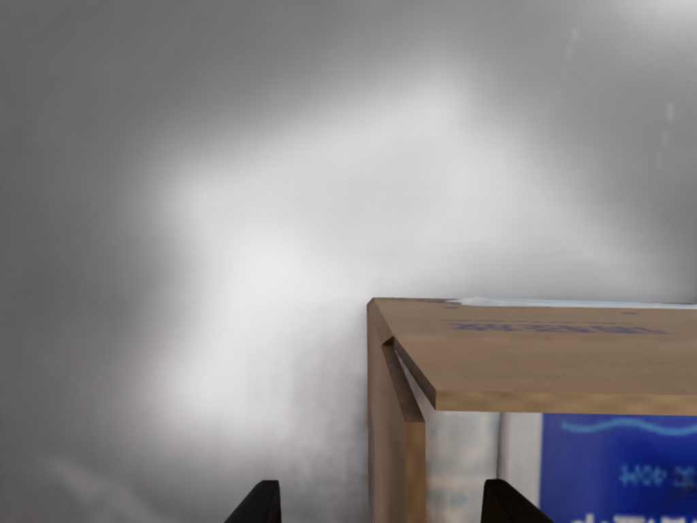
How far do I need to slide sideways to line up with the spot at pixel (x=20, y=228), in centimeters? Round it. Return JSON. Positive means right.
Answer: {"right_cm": -11}
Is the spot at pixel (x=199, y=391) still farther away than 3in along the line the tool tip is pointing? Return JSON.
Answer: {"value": true}
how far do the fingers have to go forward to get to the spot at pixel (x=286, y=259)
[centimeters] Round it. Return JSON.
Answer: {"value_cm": 11}
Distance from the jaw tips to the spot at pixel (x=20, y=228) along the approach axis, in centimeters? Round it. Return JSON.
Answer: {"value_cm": 12}
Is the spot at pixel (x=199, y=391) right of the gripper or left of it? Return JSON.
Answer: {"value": "left"}
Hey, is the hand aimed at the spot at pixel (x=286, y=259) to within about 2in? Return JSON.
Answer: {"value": true}
